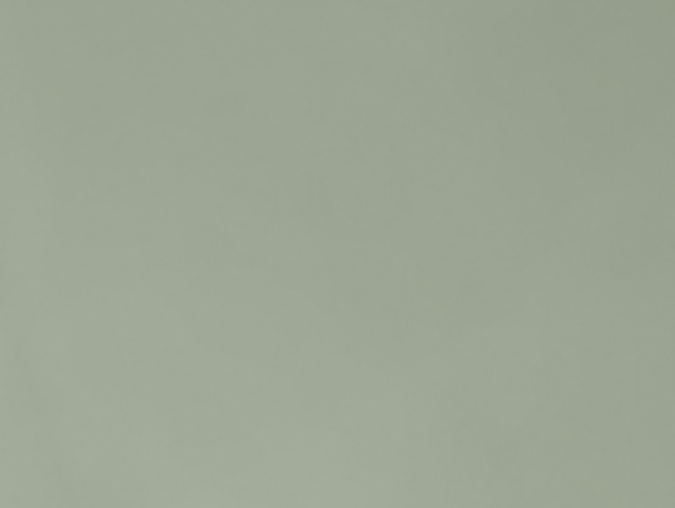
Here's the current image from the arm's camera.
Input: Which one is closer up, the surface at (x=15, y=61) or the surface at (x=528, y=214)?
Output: surface at (x=528, y=214)
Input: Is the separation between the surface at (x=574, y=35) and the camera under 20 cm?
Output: yep
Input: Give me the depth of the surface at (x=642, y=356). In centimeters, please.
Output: 8.6
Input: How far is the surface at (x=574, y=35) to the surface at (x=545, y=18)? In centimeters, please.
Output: 0.3
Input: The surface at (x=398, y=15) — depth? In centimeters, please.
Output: 10.6
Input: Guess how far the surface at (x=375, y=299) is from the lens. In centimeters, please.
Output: 10.4
